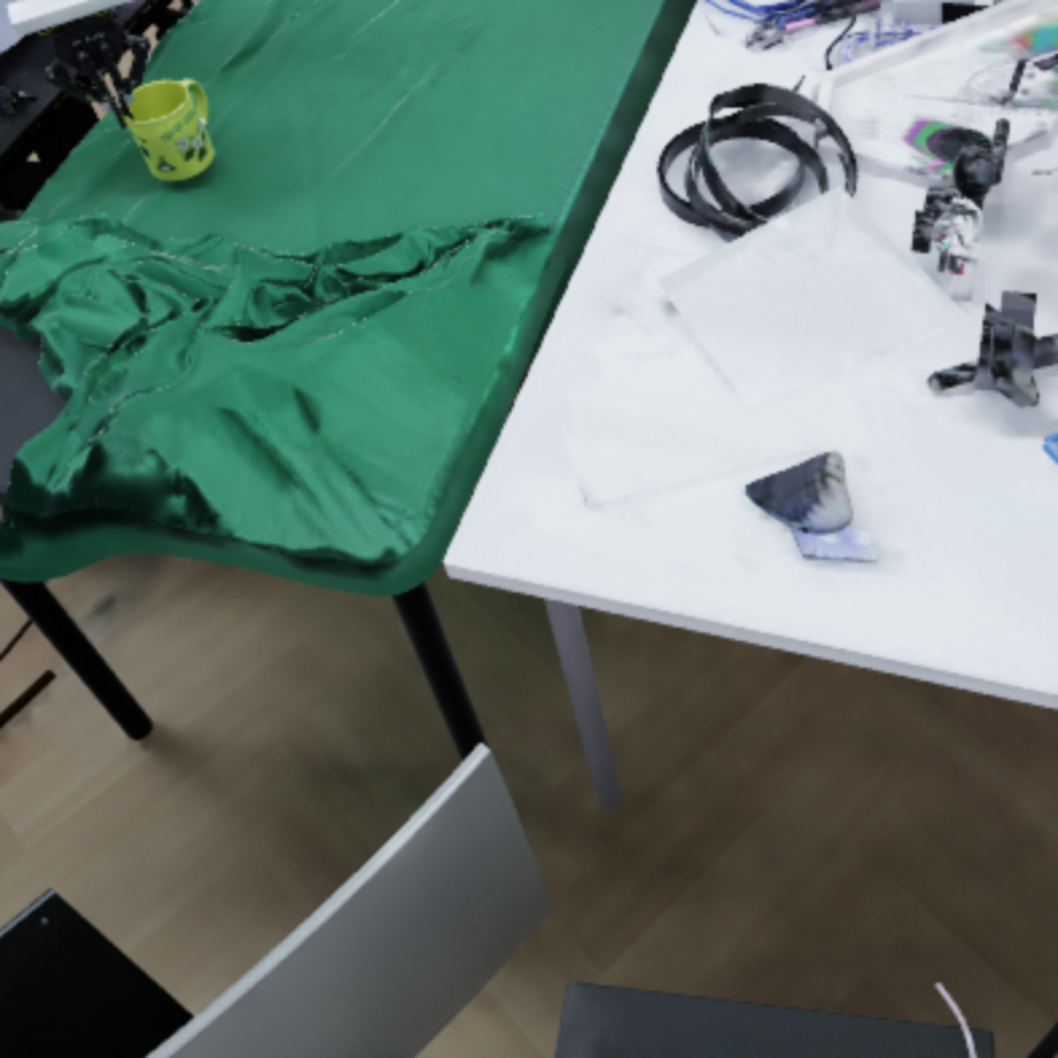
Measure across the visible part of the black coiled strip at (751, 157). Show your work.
Actual size ≈ 23.7 cm
Edges: (660, 190), (839, 126)
Apparent size = √((839 - 660)² + (190 - 126)²) = 190 px
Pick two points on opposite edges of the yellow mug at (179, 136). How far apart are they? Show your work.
Actual size ≈ 12.5 cm
Edges: (153, 83), (198, 174)
Apparent size = √((198 - 153)² + (174 - 83)²) = 102 px
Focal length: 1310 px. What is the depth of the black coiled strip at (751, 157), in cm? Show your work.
Distance from the camera = focal length × actual size / apparent size = 1310 × 23.7 / 190 = 163.4 cm
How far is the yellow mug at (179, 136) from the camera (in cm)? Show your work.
Distance from the camera = focal length × actual size / apparent size = 1310 × 12.5 / 102 = 160.5 cm
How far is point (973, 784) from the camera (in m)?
1.83
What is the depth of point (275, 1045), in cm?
128.2
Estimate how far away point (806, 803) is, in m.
1.83
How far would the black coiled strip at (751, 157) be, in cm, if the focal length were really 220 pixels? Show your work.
Distance from the camera = focal length × actual size / apparent size = 220 × 23.7 / 190 = 27.4 cm
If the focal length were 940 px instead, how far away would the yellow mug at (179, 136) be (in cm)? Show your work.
Distance from the camera = focal length × actual size / apparent size = 940 × 12.5 / 102 = 115.2 cm
